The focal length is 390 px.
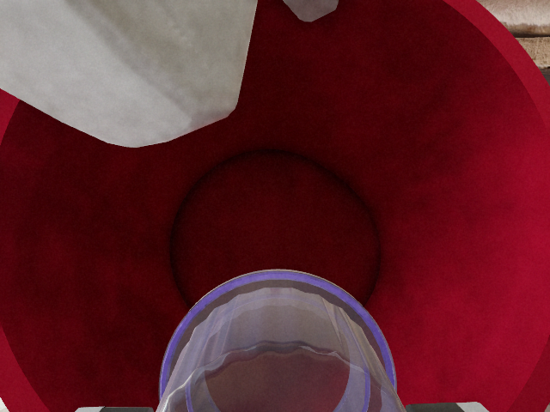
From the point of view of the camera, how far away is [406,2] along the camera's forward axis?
15.4 centimetres

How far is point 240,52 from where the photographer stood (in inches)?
3.46

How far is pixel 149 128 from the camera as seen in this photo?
0.086 m

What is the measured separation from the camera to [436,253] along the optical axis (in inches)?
8.28

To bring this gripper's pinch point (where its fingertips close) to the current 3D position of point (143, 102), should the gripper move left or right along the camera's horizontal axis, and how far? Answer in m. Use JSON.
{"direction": "left", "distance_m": 0.027}

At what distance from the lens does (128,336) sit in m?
0.182

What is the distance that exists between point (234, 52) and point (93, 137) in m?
0.115

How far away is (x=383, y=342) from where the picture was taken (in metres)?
0.105

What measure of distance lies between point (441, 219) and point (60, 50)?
0.634 feet

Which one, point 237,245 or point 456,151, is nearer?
point 456,151

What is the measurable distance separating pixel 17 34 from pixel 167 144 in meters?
0.170

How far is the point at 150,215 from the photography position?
0.253 m

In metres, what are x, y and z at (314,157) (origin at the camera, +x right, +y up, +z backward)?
(0.031, 0.038, -0.303)

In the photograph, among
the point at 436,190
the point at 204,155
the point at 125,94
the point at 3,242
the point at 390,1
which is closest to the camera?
the point at 125,94

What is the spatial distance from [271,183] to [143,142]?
213mm

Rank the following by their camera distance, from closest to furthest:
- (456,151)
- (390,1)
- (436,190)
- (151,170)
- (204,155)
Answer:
(390,1)
(456,151)
(436,190)
(151,170)
(204,155)

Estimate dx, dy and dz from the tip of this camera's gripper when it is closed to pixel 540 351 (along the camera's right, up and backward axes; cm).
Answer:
(8.2, 0.4, -3.8)

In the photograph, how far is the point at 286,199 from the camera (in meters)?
0.303

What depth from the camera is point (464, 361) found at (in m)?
0.148

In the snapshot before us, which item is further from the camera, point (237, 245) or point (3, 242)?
point (237, 245)

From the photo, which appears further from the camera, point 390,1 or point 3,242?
point 390,1

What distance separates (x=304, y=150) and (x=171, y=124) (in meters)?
0.224

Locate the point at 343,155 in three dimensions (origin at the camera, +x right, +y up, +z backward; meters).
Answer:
(0.049, 0.036, -0.277)

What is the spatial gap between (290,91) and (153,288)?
14.9cm

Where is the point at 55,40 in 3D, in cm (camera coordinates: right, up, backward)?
(-3.7, 2.8, -6.5)

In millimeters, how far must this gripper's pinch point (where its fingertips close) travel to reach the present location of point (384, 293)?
197

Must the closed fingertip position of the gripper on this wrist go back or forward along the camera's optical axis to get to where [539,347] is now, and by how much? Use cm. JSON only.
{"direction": "forward", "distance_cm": 3.9}
